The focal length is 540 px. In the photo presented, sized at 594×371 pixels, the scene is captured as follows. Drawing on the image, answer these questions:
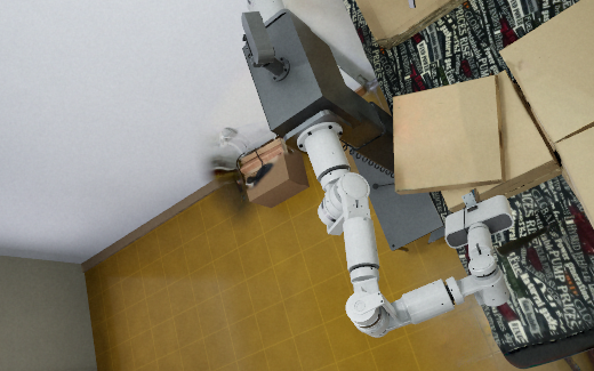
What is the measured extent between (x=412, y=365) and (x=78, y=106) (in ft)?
6.372

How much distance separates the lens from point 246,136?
10.094 feet

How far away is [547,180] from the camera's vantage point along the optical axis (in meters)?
1.598

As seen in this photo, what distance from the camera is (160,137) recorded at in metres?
2.844

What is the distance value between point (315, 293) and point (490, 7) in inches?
65.36

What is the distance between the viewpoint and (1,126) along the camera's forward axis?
2.415m

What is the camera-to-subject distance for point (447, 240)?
4.308 ft

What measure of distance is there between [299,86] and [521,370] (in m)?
1.609

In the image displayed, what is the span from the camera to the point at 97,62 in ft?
7.347

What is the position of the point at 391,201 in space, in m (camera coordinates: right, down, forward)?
(0.425, 0.072, 2.427)

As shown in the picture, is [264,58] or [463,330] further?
[463,330]

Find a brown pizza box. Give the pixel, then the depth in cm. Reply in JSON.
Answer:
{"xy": [441, 145], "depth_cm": 161.3}

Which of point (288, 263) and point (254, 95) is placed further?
point (288, 263)

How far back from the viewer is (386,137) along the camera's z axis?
1883 mm

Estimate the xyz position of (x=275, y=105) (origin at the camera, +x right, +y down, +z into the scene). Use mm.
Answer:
(-58, -218, 1472)

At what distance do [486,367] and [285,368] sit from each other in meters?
1.058

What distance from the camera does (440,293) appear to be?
1.166 m
